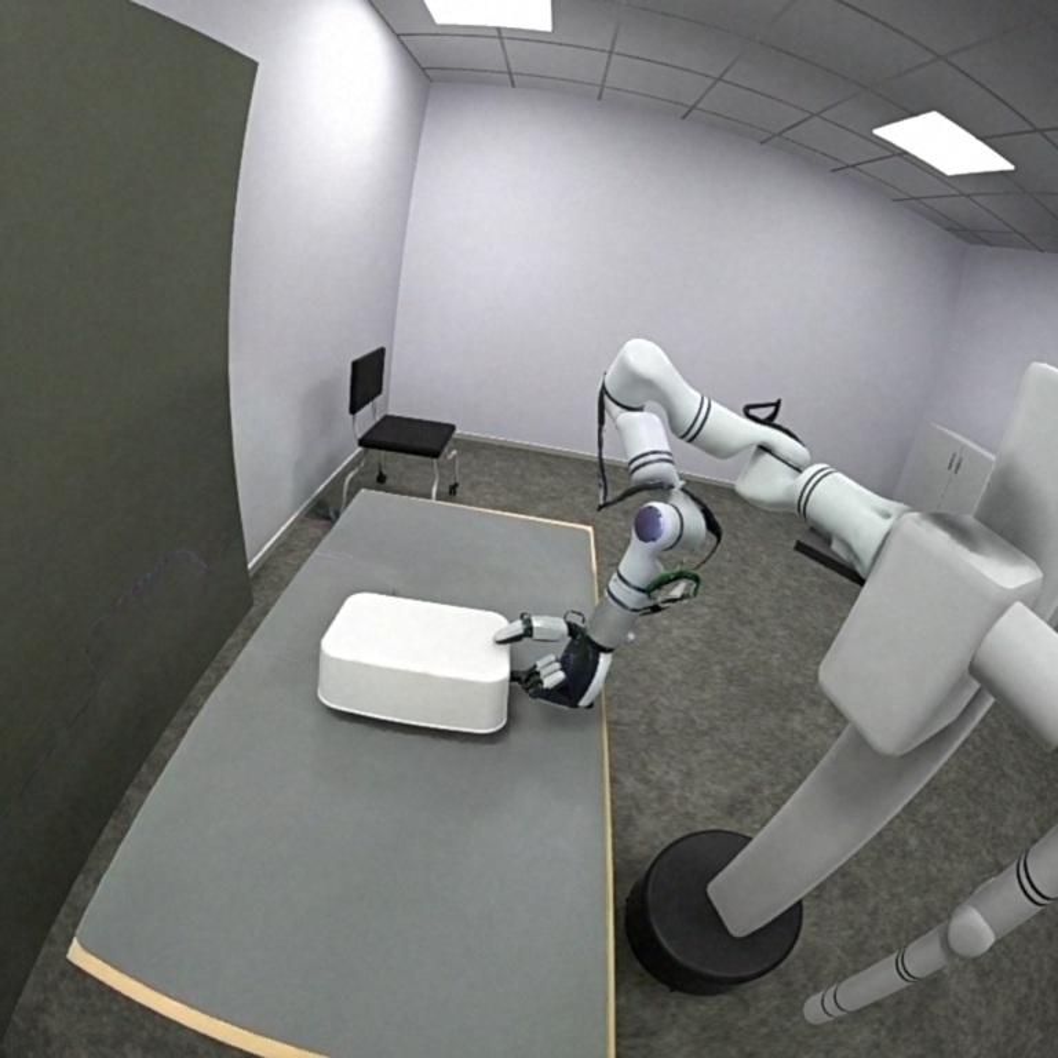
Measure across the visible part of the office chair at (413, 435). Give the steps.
Physical size ≈ 48.8 cm
Edges: (354, 431), (450, 439)
Size in pixels = √((450 - 354)² + (439 - 431)²) = 96 px
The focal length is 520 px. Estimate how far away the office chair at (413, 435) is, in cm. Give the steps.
Depth = focal length × physical size / size in pixels = 520 × 48.8 / 96 = 264.3 cm
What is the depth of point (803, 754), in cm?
167.5
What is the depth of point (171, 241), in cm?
98.3
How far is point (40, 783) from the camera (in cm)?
72.9
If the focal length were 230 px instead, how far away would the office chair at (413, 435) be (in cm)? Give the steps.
Depth = focal length × physical size / size in pixels = 230 × 48.8 / 96 = 116.9 cm
